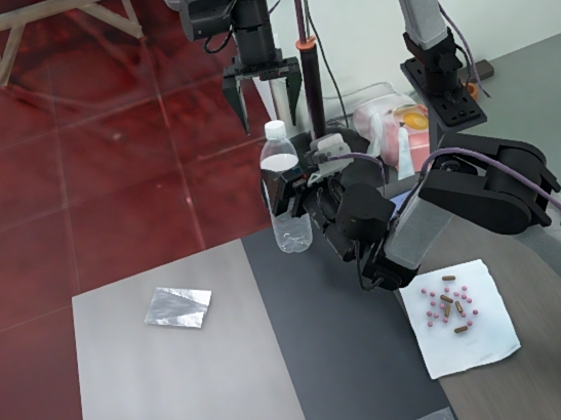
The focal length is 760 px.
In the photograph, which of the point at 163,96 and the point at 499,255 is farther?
the point at 163,96

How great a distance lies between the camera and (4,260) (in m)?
2.418

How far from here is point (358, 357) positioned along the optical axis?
1143 millimetres

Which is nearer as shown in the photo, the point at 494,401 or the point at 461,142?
the point at 461,142

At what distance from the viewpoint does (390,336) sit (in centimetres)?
115.5

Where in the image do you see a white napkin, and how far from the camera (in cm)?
[501, 334], 112.2 cm

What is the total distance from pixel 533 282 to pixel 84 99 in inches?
82.39

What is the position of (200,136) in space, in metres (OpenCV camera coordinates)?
(-0.276, -0.253, 2.614)

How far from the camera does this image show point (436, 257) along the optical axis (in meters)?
1.228

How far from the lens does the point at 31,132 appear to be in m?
2.788

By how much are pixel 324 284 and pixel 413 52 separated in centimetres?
45.1

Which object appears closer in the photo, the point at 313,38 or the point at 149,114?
the point at 313,38

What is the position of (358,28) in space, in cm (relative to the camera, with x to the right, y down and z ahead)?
(23.7, -55.3, 229.8)

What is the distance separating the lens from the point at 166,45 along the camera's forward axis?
2.972 meters

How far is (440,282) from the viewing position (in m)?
1.195

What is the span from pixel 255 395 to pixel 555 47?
6.318 ft

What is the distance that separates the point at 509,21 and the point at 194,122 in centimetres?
111.4

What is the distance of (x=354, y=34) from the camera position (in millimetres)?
2309
